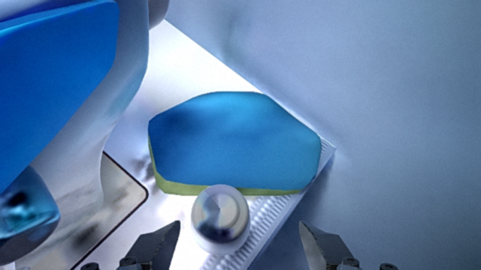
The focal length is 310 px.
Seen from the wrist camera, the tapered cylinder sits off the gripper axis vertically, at 1.0 in down.
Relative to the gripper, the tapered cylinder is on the left.
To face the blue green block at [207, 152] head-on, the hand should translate 1.3 in to the left and 0.7 in up.
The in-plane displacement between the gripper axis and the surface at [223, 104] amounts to 0.7 in to the left and 2.5 in up.
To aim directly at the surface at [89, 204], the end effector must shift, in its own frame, down.
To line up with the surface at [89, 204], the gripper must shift left.
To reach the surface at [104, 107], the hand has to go left.
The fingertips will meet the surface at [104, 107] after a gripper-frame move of 3.6 in to the left, 2.7 in up and 1.2 in forward.
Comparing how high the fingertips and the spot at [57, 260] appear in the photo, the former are higher.
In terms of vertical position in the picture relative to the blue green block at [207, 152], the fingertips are further down.
